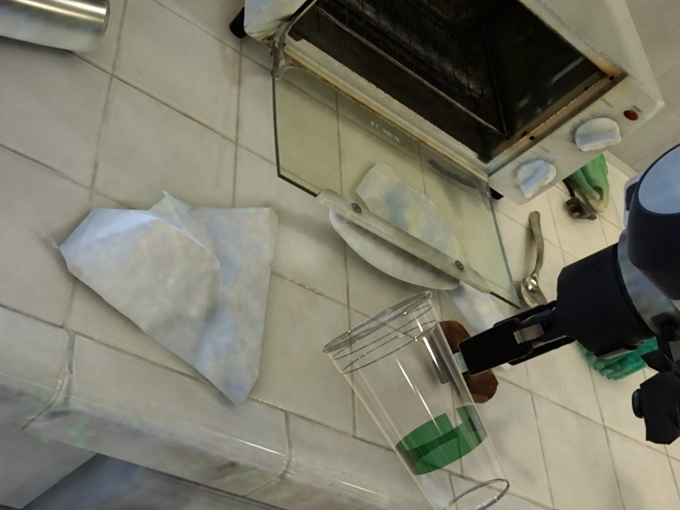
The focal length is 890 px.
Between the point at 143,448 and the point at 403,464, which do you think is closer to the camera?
the point at 143,448

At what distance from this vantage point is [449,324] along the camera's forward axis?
732 millimetres

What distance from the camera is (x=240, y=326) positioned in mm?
587

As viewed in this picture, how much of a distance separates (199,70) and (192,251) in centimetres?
22.7

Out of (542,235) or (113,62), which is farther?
(542,235)

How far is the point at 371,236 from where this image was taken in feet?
2.332

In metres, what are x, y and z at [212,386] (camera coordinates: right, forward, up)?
(-0.081, 0.562, -0.083)

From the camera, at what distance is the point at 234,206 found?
2.180 feet

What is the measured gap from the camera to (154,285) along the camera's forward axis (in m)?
0.540

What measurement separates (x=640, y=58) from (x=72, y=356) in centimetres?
62.2

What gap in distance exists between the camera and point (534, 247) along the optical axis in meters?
0.966

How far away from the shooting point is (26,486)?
612 millimetres

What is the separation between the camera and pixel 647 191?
48.0cm

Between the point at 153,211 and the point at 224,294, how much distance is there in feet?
0.241

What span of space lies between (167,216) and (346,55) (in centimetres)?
31.9

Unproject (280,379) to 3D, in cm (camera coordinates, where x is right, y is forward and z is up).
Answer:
(-4.1, 60.5, -8.5)

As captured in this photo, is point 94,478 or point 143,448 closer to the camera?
point 143,448
